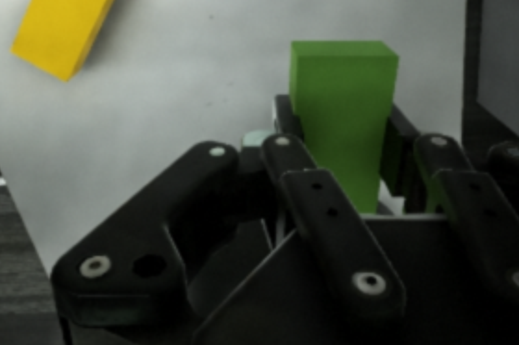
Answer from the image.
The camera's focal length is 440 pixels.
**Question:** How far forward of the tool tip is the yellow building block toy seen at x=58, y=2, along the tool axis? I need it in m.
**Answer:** Roughly 0.070 m

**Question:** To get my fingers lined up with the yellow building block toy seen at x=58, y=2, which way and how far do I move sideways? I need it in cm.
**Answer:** Left by 12.5 cm

